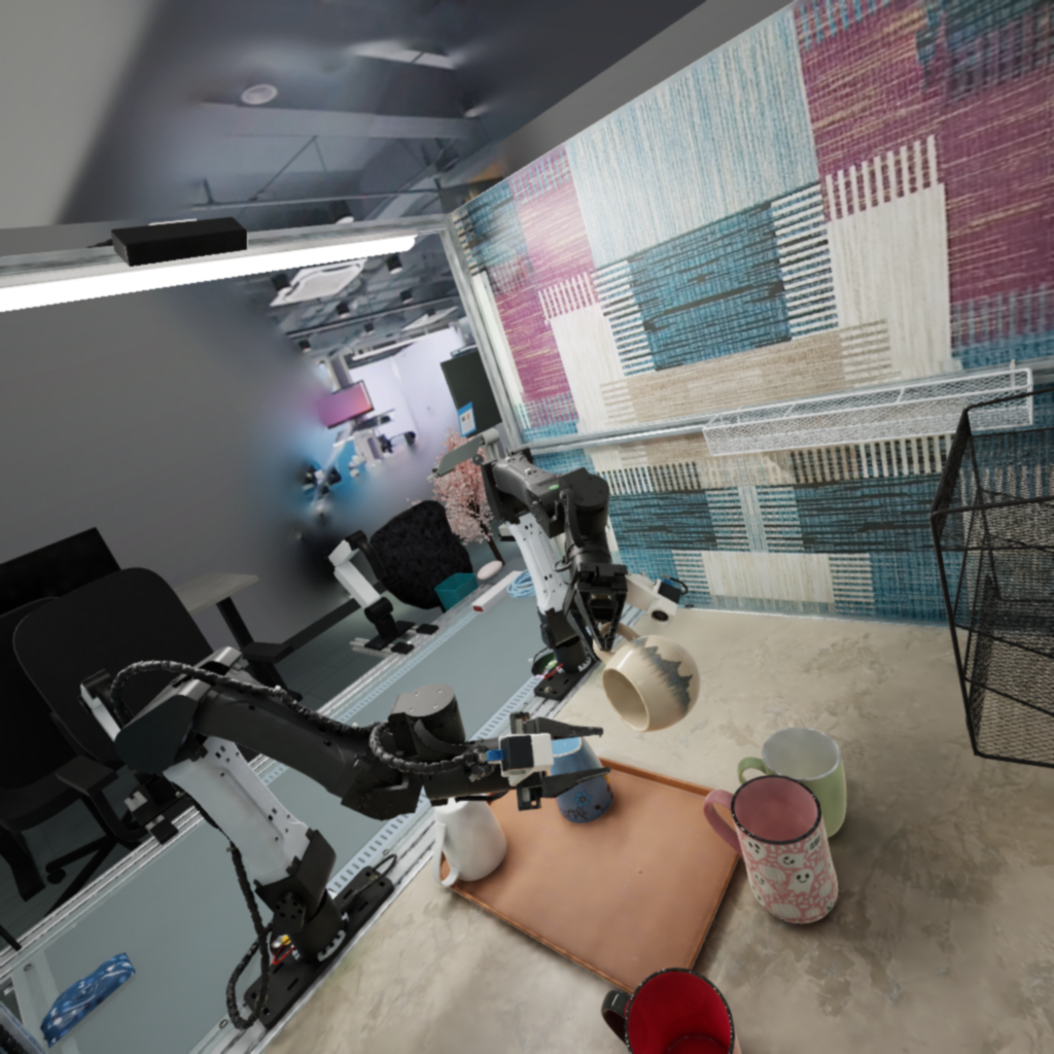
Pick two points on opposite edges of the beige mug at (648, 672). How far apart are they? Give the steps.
Real size ≈ 11.1 cm
Edges: (608, 699), (684, 648)
Size in the image = √((684 − 608)² + (699 − 648)²) = 92 px
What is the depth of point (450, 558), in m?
1.936
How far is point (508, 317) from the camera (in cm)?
128.4
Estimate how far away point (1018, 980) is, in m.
0.501
